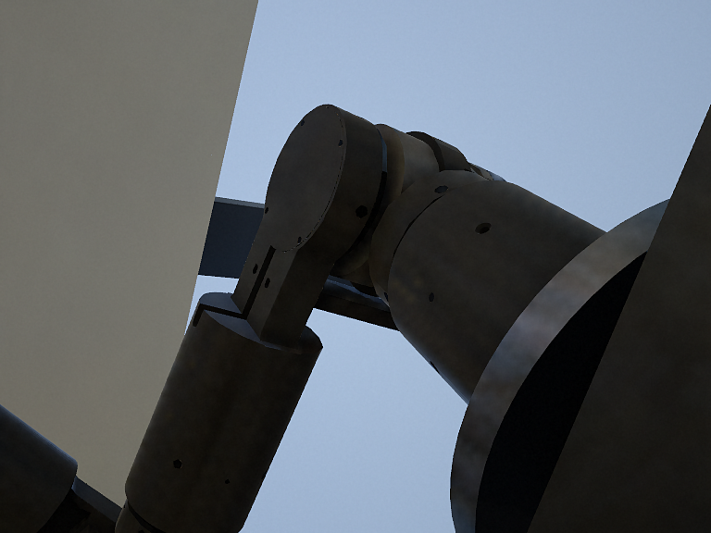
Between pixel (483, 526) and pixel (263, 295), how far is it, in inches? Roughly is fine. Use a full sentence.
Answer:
Measured point to point, pixel (263, 295) and pixel (483, 526) are 8 inches apart.
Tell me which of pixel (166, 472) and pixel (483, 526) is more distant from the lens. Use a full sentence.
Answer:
Of pixel (166, 472) and pixel (483, 526), the one sitting further away is pixel (166, 472).
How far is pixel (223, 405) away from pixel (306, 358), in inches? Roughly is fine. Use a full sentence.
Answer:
Pixel (306, 358) lies at a distance from pixel (223, 405) of about 2 inches.
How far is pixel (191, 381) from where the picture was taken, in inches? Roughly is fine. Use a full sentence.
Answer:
Pixel (191, 381) is at a depth of 15 inches.
